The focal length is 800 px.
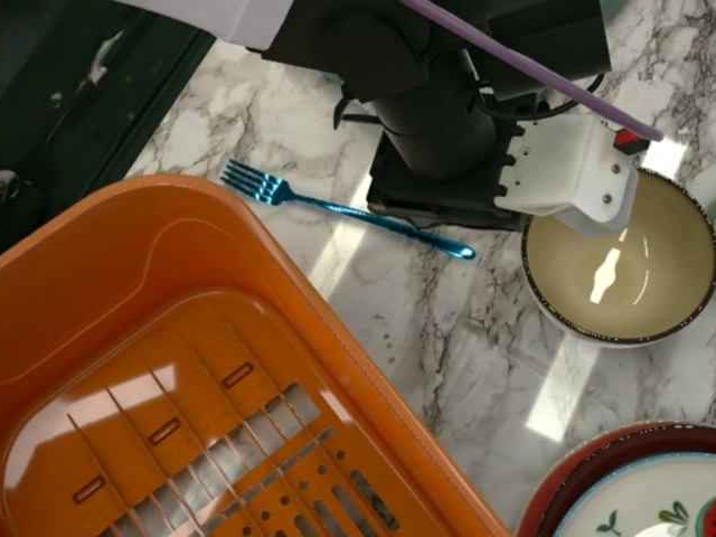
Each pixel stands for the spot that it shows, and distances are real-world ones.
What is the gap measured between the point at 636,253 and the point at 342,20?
0.350 meters

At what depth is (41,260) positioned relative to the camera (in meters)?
0.480

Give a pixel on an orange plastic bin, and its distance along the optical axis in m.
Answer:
(200, 282), 0.593 m

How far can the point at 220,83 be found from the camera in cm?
70.0

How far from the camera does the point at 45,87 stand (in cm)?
71.7

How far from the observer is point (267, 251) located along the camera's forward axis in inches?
17.74

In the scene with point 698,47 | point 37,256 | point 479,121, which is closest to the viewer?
point 479,121

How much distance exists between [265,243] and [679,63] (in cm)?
40.8

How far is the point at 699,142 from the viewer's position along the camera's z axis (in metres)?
0.627

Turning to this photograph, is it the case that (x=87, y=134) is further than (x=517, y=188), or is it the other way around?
(x=87, y=134)

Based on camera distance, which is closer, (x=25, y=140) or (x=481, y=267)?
(x=481, y=267)

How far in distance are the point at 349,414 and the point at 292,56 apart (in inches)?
11.32

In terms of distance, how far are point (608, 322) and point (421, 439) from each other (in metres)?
0.225

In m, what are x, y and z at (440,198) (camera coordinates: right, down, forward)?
(0.049, -0.042, 0.474)

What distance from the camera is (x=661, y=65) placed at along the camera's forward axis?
655mm

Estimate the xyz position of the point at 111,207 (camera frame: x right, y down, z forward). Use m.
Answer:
(-0.146, -0.036, 0.481)

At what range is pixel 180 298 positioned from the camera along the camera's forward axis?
1.964 feet

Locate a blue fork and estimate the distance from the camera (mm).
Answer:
(274,195), 653 mm

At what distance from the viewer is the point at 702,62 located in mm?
652
